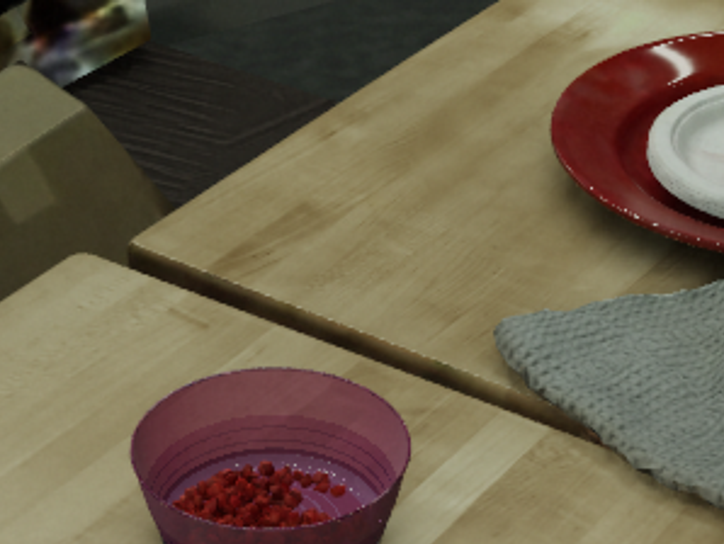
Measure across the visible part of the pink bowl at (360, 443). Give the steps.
Actual size ~ 11.3 cm
Edges: (139, 482), (400, 482)
Apparent size = 400 - 139 = 261 px
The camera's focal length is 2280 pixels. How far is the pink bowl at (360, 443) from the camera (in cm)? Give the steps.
Distance from the camera = focal length * actual size / apparent size = 2280 * 11.3 / 261 = 98.7 cm
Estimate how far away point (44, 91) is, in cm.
274.0
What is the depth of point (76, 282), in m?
1.159
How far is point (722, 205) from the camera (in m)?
1.170
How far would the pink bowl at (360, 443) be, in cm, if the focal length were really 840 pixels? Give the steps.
Distance from the camera = focal length * actual size / apparent size = 840 * 11.3 / 261 = 36.4 cm
